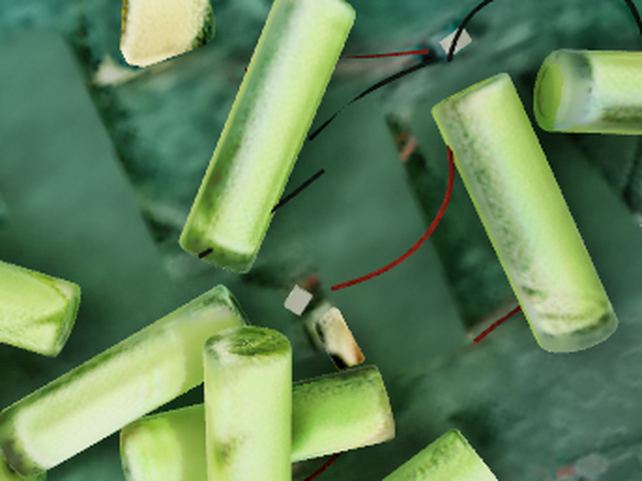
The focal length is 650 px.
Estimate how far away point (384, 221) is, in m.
0.13
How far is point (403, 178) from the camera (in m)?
0.13
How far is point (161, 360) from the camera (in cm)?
12.0
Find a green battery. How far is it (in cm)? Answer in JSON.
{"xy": [248, 470], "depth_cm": 10.7}
